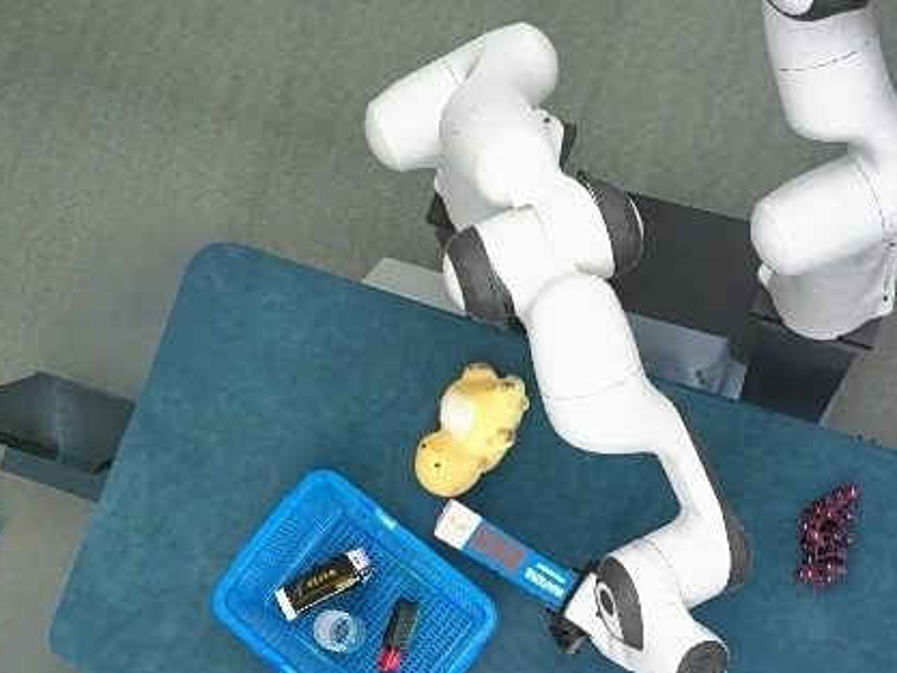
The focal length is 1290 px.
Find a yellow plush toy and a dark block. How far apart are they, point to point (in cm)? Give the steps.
Yellow plush toy: pixel (457, 459), depth ≈ 180.6 cm
Dark block: pixel (396, 648), depth ≈ 182.9 cm
Gap across the image ≈ 28.1 cm
Depth gap = 182.9 - 180.6 = 2.3 cm
Straight-line distance = √(gap across the image² + depth gap²) = √(28.1² + 2.3²) = 28.2 cm
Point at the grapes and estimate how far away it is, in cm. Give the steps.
Pixel: (809, 575)
Opposite edges: (821, 588), (830, 494)
Span in the image = √((830 - 821)² + (588 - 494)²) = 94 px
Real span ≈ 12.9 cm
Depth = focal length × real span / span in the image = 1290 × 12.9 / 94 = 177.0 cm
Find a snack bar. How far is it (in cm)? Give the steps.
Pixel: (332, 585)
Opposite edges: (281, 606), (369, 559)
Span in the image = √((369 - 281)² + (606 - 559)²) = 100 px
Real span ≈ 14.6 cm
Depth = focal length × real span / span in the image = 1290 × 14.6 / 100 = 188.3 cm
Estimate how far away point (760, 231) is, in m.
1.49
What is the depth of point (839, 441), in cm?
178.8
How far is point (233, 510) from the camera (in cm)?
196.2
